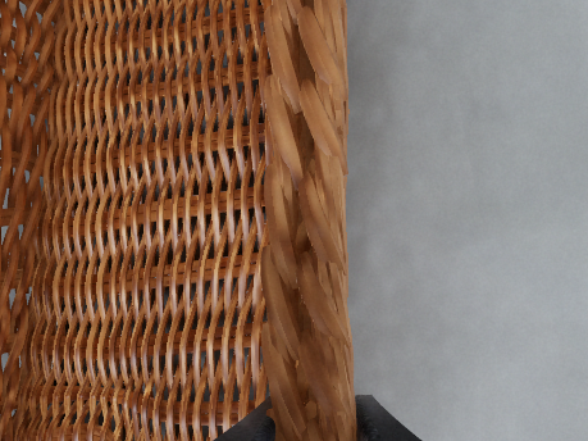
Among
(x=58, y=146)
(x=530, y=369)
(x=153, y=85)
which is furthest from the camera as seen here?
(x=58, y=146)

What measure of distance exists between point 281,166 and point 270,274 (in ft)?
0.062

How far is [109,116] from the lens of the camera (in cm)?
20.9

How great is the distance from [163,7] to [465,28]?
11.5 cm

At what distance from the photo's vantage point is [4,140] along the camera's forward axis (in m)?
0.210

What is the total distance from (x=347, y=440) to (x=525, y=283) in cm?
10.4

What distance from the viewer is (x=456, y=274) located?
0.171 m

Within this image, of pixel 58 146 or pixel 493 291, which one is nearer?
pixel 493 291

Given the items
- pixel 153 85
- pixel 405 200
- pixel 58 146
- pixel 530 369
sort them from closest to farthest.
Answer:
1. pixel 530 369
2. pixel 405 200
3. pixel 153 85
4. pixel 58 146

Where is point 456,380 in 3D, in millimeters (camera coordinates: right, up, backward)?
(53, -51, -167)

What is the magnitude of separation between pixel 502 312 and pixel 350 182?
6.7 cm

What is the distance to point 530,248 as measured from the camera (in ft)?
0.535

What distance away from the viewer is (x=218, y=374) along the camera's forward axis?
0.591 ft

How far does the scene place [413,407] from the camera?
17.1 centimetres

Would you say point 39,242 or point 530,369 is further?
point 39,242

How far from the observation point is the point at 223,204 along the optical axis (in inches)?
7.32

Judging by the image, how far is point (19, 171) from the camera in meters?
0.212

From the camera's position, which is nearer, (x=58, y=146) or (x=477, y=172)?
(x=477, y=172)

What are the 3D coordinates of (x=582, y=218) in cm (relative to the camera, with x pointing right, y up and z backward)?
(9.1, 0.1, -15.9)

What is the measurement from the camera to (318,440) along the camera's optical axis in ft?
0.278

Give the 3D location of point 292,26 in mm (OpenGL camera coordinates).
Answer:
(0, 35, -95)

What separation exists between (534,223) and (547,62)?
0.178ft

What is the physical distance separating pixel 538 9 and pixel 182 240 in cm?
14.7
